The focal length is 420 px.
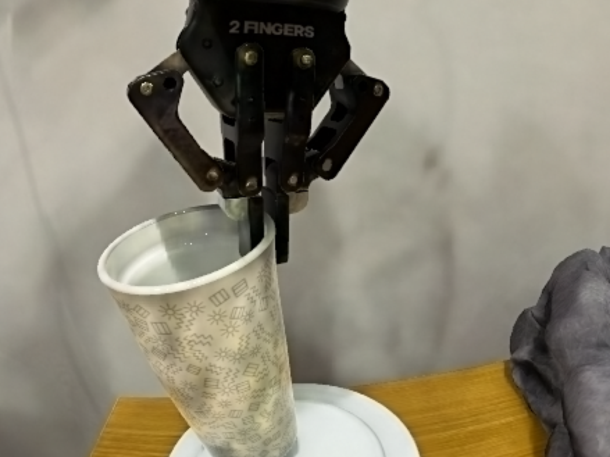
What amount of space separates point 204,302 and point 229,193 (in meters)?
0.05

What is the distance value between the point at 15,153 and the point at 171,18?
0.26 metres

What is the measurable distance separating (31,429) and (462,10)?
97.6 centimetres

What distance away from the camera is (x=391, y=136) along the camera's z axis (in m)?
0.42

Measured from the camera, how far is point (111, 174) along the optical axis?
1.471ft

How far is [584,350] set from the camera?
0.754ft

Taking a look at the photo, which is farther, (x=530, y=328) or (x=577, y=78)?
(x=577, y=78)

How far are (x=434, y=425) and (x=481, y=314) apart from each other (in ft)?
0.84

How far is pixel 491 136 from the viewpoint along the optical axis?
417mm

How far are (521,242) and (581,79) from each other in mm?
209

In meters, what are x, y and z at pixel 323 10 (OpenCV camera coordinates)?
(0.007, -0.099, 0.174)

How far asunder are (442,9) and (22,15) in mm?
477

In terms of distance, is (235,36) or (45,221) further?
(45,221)

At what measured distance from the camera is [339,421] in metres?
0.29

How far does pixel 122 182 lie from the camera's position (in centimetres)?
45.2

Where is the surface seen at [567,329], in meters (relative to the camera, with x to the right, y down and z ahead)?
(0.176, 0.071, 0.241)

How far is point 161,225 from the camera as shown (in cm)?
23.2

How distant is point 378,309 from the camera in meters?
0.50

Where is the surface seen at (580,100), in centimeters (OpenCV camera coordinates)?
(31.3, -14.6, 39.4)

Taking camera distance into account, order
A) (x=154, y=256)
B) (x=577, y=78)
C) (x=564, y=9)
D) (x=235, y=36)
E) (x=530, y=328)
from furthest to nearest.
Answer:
(x=577, y=78), (x=564, y=9), (x=530, y=328), (x=154, y=256), (x=235, y=36)

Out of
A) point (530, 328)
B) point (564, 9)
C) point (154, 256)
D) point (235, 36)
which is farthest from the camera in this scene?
point (564, 9)

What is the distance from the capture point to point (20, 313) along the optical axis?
0.53 meters
